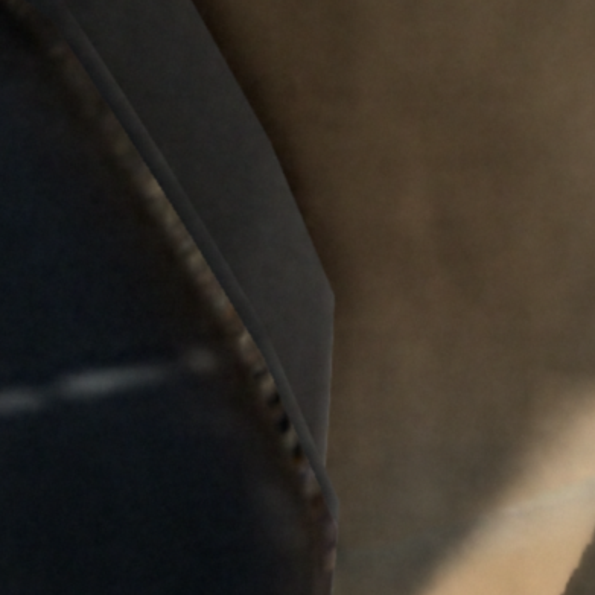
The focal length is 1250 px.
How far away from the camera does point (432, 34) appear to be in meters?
0.07

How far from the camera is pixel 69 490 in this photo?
5.5cm

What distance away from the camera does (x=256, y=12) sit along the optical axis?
72mm

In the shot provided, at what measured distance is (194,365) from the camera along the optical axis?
5.1 centimetres

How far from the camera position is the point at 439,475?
0.09 meters

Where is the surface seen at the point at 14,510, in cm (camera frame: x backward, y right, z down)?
(-5.6, -1.3, 0.9)

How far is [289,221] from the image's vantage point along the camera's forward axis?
0.07 m

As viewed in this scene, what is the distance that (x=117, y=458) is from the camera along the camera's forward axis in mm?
54

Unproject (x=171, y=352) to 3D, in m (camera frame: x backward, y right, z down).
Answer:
(-0.050, -0.005, 0.002)

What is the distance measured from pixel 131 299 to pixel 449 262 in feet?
0.12

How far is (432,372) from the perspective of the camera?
87 millimetres

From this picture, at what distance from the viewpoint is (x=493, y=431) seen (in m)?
0.09

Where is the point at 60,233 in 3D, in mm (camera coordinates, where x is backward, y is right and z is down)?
(-47, -9, -2)
